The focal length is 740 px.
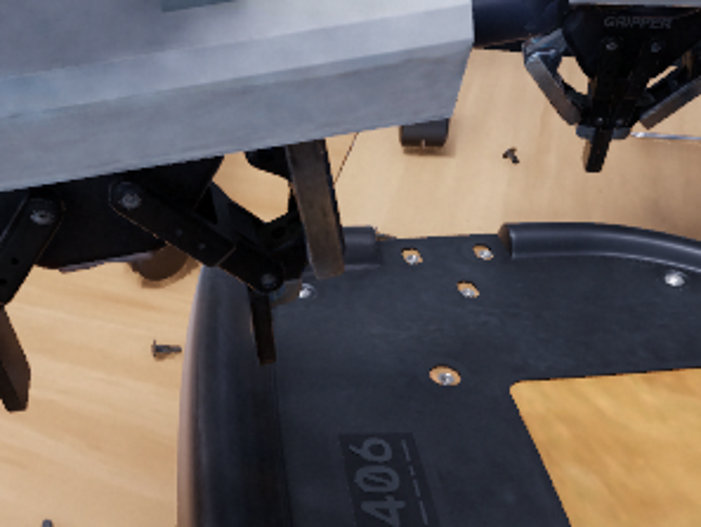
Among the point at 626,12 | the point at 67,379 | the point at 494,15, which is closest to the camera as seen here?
the point at 494,15

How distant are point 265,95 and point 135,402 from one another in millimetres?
450

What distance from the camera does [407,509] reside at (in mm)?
363

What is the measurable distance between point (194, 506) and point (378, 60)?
0.26m

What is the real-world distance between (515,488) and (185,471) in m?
0.16

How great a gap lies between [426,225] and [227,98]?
58.3cm

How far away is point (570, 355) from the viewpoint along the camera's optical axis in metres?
0.46

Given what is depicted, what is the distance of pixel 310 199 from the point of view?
21.9cm

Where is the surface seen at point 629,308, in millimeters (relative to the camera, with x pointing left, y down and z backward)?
(-175, 28, -505)

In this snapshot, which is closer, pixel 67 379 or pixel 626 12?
pixel 626 12

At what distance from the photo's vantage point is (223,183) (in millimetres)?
720

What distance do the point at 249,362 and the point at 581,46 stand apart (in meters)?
0.30

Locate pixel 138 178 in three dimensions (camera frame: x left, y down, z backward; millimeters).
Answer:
(60, -24, -202)

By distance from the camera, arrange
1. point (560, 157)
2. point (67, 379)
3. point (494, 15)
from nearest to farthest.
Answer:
point (494, 15) → point (67, 379) → point (560, 157)

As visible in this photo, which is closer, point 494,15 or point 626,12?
point 494,15

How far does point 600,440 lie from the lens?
1.357 ft

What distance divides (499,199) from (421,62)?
0.62 meters

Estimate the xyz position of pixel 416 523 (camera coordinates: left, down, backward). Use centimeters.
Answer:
(-2.9, 12.2, -35.9)

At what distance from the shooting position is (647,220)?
0.69 metres

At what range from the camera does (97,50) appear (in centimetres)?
9.4

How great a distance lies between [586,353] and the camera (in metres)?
0.47

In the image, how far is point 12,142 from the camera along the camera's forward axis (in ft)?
0.32
